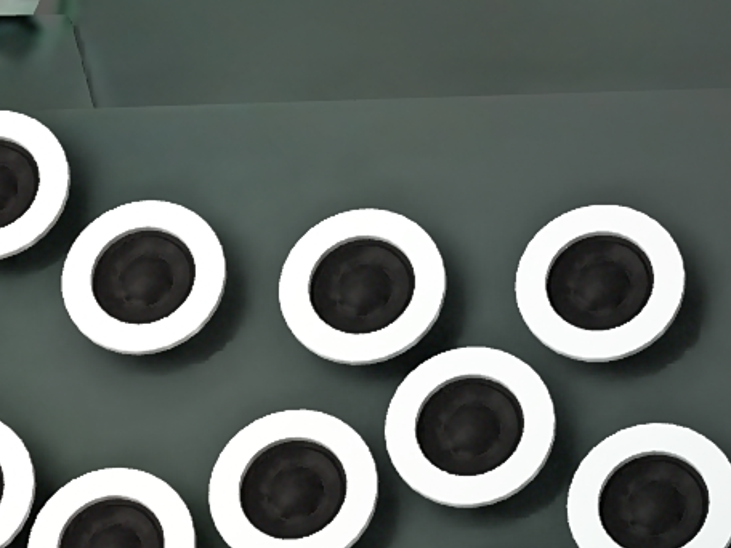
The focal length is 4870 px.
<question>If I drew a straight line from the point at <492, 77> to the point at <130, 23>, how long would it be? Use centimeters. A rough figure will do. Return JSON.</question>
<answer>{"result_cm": 6}</answer>
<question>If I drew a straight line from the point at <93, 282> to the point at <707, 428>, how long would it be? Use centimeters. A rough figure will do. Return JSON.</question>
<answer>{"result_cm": 10}</answer>
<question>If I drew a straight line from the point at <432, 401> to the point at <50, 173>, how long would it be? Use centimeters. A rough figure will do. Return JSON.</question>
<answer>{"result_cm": 8}</answer>
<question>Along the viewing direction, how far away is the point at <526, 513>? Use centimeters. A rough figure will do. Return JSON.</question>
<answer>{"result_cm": 76}</answer>
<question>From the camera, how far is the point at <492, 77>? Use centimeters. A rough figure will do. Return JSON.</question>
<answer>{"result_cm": 81}</answer>
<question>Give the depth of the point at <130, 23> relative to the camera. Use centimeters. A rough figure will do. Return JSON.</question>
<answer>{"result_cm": 83}</answer>
